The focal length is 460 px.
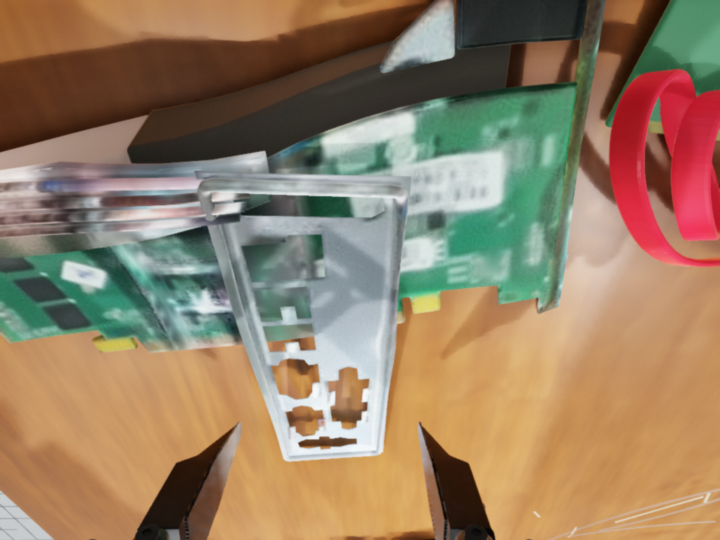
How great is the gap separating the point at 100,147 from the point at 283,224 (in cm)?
5.5

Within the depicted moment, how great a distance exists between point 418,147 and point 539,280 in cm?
5.9

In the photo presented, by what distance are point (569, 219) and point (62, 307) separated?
0.497ft

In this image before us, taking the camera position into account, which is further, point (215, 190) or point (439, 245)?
point (439, 245)

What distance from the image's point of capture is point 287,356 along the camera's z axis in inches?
6.23

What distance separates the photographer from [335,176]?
0.340 feet

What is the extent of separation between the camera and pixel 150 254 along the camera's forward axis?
123 mm

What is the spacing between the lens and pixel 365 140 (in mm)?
108

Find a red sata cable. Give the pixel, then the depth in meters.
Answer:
(700, 202), 0.120 meters

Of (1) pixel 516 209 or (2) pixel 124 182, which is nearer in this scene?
(2) pixel 124 182

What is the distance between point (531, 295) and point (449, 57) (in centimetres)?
7.5

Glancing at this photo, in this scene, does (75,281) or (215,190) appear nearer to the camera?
(215,190)

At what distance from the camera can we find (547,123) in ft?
0.350

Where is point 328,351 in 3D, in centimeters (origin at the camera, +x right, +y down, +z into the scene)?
(-1.1, 2.8, 15.8)

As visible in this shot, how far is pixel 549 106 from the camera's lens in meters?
0.104

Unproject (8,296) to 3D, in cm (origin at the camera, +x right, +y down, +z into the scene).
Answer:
(-10.5, 0.8, 13.7)

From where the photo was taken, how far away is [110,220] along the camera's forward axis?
106mm

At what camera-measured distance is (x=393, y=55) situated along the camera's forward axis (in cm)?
10.3
